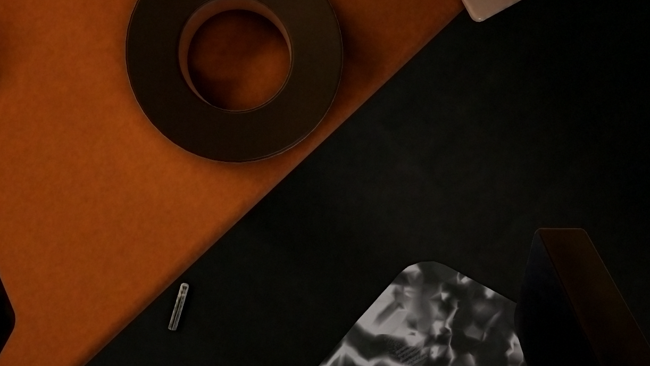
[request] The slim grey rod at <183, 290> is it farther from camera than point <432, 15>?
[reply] Yes.
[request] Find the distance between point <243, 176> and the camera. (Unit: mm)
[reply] Around 205 mm.
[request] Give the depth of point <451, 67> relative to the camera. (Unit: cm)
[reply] Around 77.0 cm.
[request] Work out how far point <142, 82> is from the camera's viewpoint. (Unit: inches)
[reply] Around 7.2 in.
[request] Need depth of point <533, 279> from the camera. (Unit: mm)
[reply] Around 95 mm.
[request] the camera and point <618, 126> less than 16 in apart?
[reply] No.
